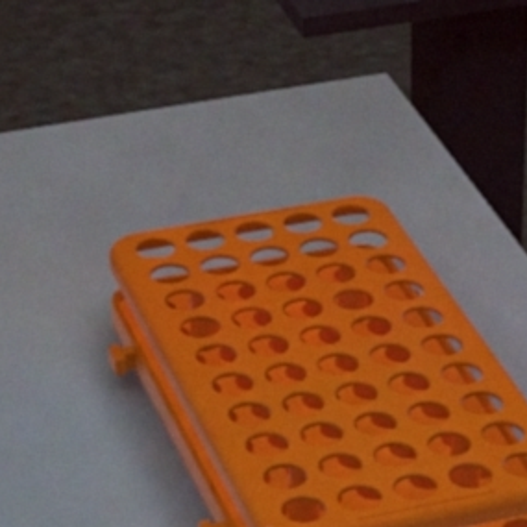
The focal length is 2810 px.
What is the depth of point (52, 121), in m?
2.644
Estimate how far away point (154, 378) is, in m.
1.172
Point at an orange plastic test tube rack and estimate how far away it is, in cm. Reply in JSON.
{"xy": [317, 416], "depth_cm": 110.1}
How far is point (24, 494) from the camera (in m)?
1.134
